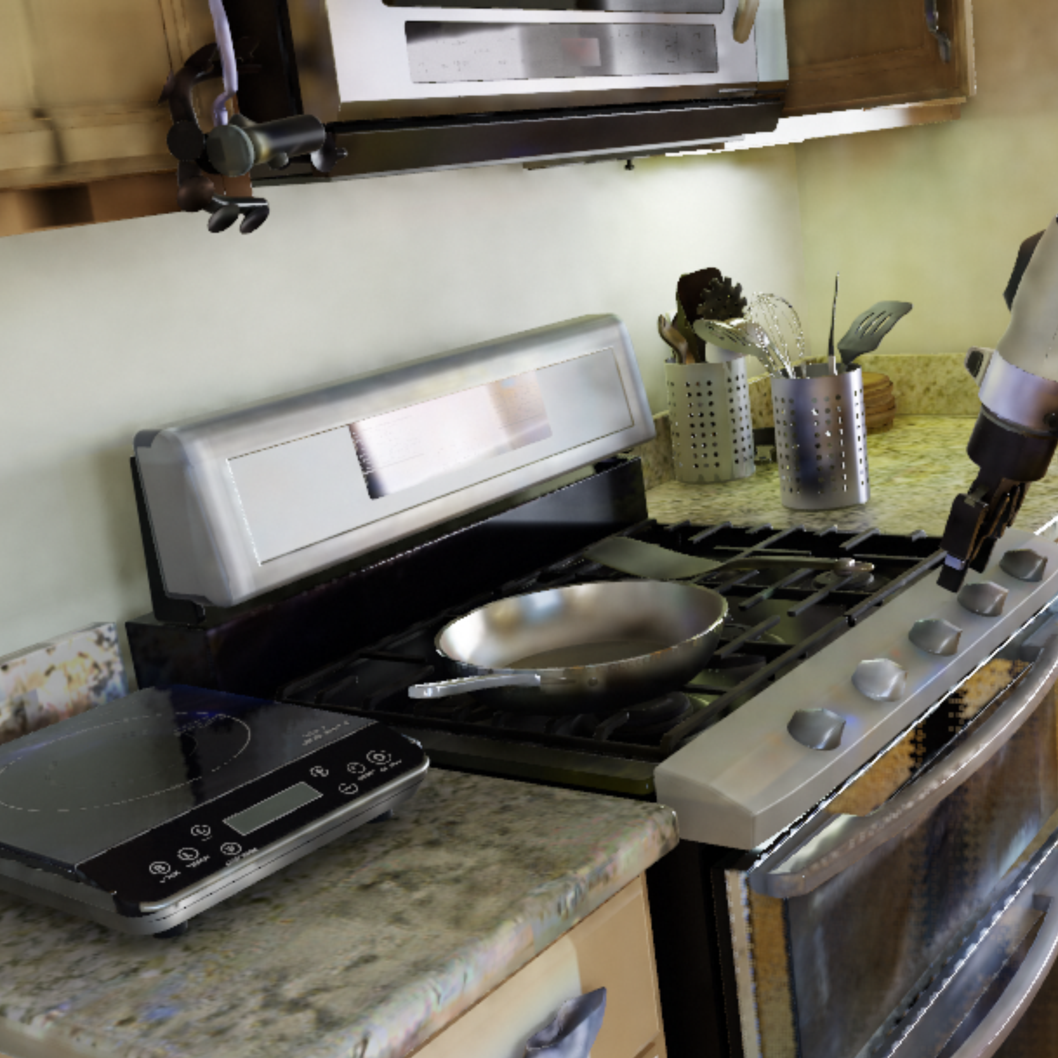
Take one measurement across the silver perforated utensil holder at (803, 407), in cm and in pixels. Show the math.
Actual span ≈ 11.8 cm
Edge pixels: (776, 441), (866, 433)
Apparent span = √((866 - 776)² + (441 - 433)²) = 90 px
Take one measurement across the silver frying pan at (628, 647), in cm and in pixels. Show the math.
Actual span ≈ 24.0 cm
Edge pixels: (445, 662), (720, 634)
Apparent span = √((720 - 445)² + (662 - 634)²) = 276 px
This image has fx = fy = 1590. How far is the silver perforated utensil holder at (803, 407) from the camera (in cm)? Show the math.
Distance = focal length · actual span / apparent span = 1590 · 11.8 / 90 = 208.5 cm
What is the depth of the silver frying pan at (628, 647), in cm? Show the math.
Distance = focal length · actual span / apparent span = 1590 · 24.0 / 276 = 138.3 cm
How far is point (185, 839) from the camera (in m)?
1.120
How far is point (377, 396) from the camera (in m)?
1.671
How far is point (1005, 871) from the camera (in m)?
1.708
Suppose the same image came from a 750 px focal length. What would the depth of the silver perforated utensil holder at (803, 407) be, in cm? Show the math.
Distance = focal length · actual span / apparent span = 750 · 11.8 / 90 = 98.3 cm
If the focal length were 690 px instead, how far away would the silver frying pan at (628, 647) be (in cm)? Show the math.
Distance = focal length · actual span / apparent span = 690 · 24.0 / 276 = 60.0 cm
